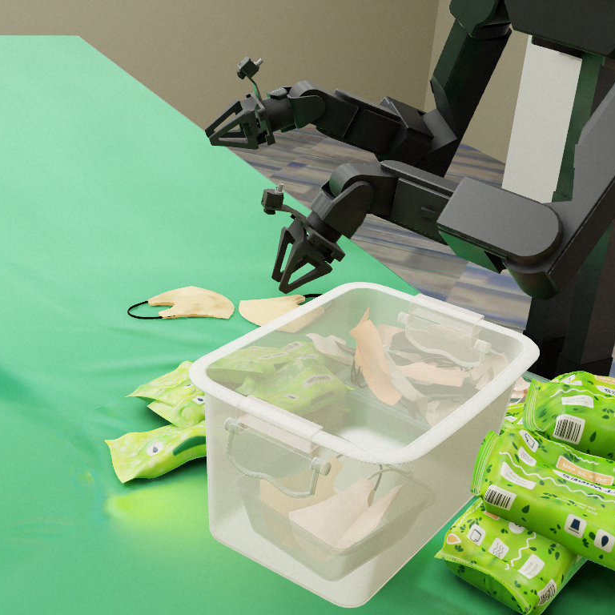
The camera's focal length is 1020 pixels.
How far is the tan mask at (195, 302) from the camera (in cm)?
148.6
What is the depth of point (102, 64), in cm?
288.1
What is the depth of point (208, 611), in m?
0.912
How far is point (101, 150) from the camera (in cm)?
214.2
